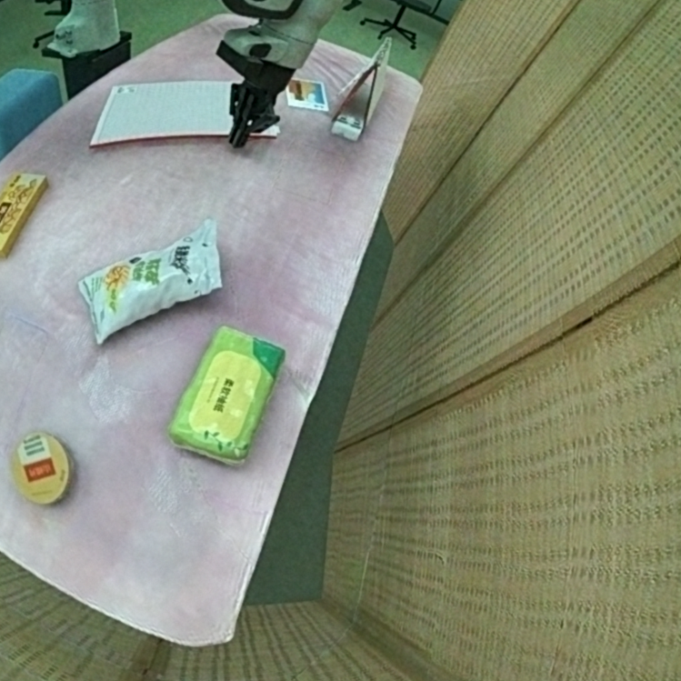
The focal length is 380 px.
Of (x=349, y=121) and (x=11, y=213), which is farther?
(x=349, y=121)

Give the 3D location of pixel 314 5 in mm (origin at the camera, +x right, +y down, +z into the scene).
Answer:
(-35, -450, 362)

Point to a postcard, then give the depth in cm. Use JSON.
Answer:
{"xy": [309, 96], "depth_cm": 72.8}

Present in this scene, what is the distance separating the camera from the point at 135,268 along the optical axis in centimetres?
40.2

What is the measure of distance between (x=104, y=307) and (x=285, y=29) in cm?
43.9

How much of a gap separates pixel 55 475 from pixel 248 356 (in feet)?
0.858

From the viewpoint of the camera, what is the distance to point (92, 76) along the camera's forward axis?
65.0cm

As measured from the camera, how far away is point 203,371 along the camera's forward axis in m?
0.367

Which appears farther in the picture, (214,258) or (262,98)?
(262,98)

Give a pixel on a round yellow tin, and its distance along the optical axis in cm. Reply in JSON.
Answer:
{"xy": [49, 466], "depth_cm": 30.7}

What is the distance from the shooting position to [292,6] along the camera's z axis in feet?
1.141

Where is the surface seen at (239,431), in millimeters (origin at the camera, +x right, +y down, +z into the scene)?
(-99, 88, 350)

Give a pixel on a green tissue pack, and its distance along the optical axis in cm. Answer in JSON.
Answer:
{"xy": [235, 360], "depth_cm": 38.1}

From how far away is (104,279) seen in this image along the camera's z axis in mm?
400

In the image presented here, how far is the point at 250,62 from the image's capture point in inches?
15.59

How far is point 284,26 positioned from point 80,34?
0.659 meters

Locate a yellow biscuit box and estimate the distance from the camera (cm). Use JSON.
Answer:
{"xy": [2, 214], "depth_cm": 38.7}

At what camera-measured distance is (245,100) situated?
0.509 m

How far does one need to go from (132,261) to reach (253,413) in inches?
10.19

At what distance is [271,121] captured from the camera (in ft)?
1.651

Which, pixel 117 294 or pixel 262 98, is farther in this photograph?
pixel 262 98
